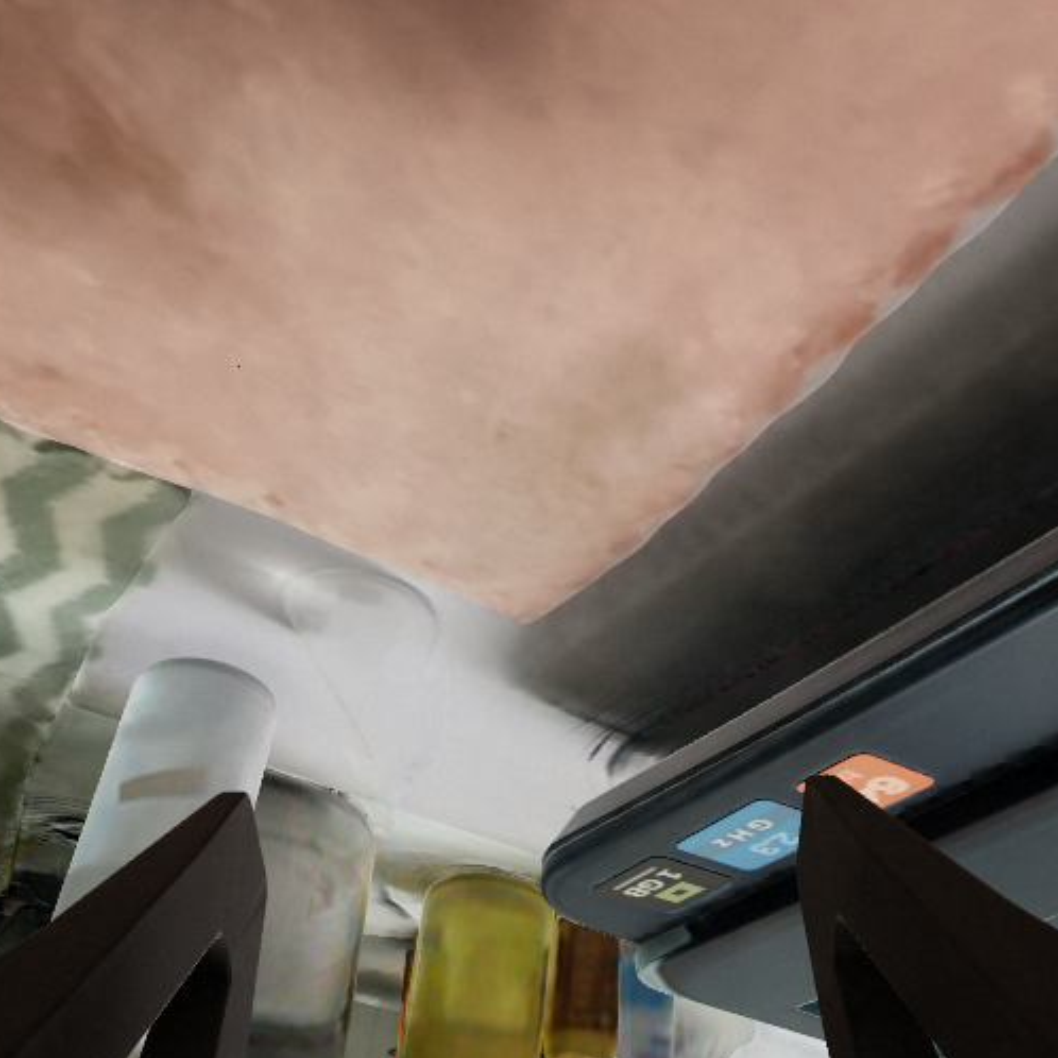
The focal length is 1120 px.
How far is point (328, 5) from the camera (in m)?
0.114
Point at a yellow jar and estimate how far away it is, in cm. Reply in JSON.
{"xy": [498, 952], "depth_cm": 30.9}
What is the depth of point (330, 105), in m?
0.123
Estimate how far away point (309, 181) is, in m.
0.131
